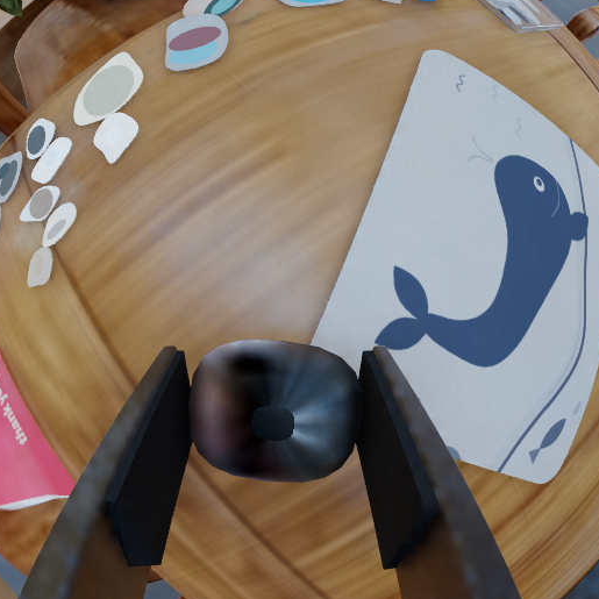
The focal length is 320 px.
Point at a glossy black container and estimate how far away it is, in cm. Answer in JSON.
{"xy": [269, 428], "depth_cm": 8.0}
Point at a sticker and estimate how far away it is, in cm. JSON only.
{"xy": [97, 94], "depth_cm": 14.7}
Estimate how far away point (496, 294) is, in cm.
15.1
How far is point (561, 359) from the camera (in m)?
0.15
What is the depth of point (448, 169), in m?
0.15
